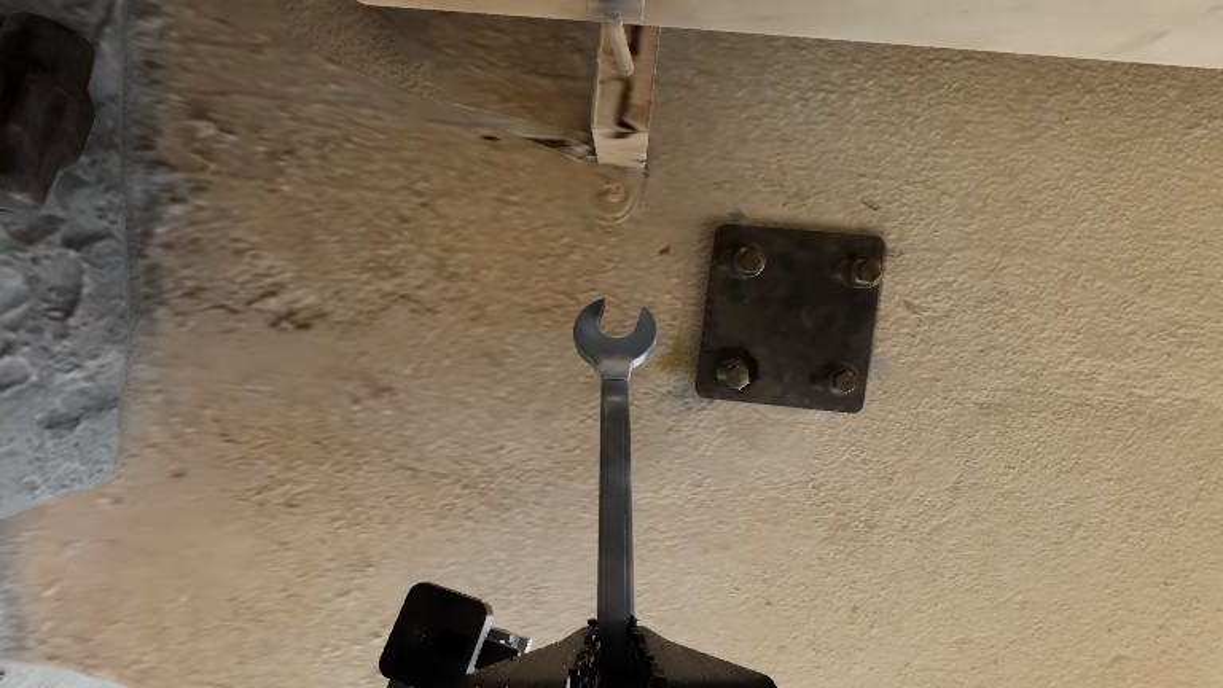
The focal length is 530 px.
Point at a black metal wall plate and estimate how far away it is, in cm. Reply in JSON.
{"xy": [776, 308], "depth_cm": 34.3}
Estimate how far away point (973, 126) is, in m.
0.33
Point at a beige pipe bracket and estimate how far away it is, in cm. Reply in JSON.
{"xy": [610, 126], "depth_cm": 27.5}
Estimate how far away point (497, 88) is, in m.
0.34
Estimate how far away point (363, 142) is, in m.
0.34
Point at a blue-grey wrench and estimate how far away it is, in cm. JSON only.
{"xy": [612, 497], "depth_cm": 18.1}
